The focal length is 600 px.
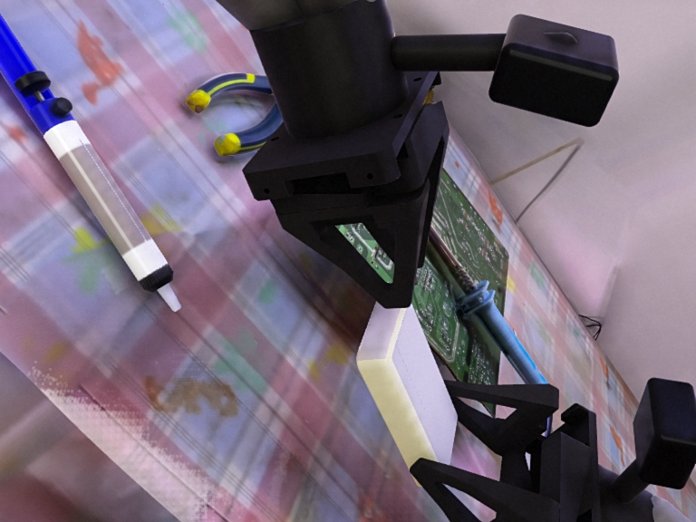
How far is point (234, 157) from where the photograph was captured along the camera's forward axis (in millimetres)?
454

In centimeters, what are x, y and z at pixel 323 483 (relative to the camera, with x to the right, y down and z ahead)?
(-1.7, 14.9, 40.0)

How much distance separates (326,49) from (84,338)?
0.19 meters

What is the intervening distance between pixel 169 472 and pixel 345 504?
14.4 cm

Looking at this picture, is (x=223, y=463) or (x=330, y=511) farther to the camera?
(x=330, y=511)

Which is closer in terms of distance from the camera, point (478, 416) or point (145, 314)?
point (145, 314)

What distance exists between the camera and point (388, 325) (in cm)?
32.6

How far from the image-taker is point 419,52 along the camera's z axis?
0.23m

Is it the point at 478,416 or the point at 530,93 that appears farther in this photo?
the point at 478,416

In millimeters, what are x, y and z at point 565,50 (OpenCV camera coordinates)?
(78, -75, 213)

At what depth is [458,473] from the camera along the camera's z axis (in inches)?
13.28

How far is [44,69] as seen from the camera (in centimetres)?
35.3

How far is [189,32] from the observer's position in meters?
0.47

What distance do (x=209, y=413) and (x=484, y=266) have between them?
0.35m

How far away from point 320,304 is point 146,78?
208 mm

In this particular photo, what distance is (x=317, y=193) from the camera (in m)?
0.26

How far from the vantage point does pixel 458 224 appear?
23.72 inches

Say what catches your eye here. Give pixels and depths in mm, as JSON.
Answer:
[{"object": "soldering iron", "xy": [475, 300], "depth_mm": 526}]
